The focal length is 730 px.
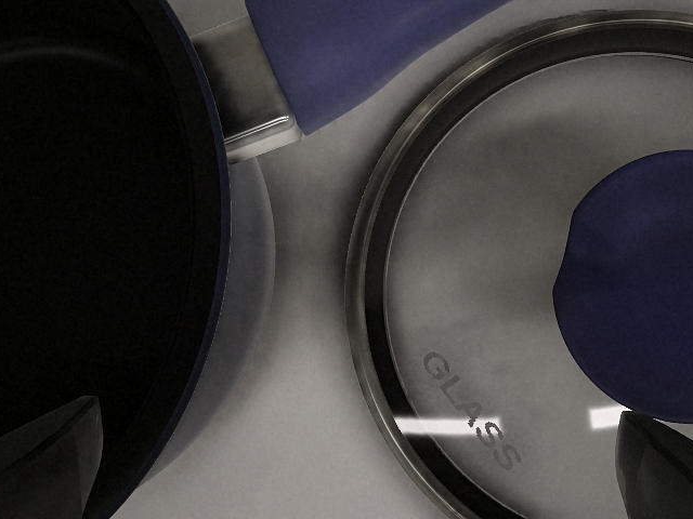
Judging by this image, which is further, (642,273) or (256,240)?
(256,240)

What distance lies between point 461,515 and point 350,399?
0.156 feet

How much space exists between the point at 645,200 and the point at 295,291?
0.357 feet

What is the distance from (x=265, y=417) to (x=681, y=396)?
0.400 feet

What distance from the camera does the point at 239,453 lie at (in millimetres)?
230

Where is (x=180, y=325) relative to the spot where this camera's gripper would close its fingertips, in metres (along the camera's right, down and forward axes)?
(-0.035, -0.016, 0.022)

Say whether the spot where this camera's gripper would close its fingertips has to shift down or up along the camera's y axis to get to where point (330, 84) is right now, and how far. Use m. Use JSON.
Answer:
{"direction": "up", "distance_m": 0.068}

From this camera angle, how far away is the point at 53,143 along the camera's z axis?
24.2 cm

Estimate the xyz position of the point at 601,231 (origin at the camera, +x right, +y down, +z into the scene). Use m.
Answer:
(0.061, -0.007, 0.173)

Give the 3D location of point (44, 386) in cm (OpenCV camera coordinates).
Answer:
(-9.7, 4.1, 23.5)

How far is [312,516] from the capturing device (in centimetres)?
22.6

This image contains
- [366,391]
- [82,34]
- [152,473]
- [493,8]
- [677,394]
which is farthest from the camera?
[82,34]

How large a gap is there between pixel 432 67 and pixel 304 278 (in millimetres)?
79

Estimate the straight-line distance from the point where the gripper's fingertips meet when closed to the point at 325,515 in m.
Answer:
0.113

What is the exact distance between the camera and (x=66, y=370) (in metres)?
0.235

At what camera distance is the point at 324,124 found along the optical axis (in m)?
0.174

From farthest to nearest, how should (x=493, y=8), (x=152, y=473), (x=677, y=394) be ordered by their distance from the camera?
(x=152, y=473) > (x=677, y=394) > (x=493, y=8)

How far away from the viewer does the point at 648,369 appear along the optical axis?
170mm

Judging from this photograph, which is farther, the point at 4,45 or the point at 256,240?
the point at 4,45

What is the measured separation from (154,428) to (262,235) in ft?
0.239

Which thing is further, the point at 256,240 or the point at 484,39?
the point at 484,39

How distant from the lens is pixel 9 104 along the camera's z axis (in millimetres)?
245

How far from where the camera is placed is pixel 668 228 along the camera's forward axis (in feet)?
0.570

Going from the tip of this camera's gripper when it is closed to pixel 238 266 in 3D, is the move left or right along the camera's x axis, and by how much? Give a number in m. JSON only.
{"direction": "left", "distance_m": 0.028}

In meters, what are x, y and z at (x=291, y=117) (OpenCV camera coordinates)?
(-0.012, -0.032, 0.164)

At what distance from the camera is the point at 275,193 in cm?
23.6

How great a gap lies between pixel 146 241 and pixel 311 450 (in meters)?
0.085
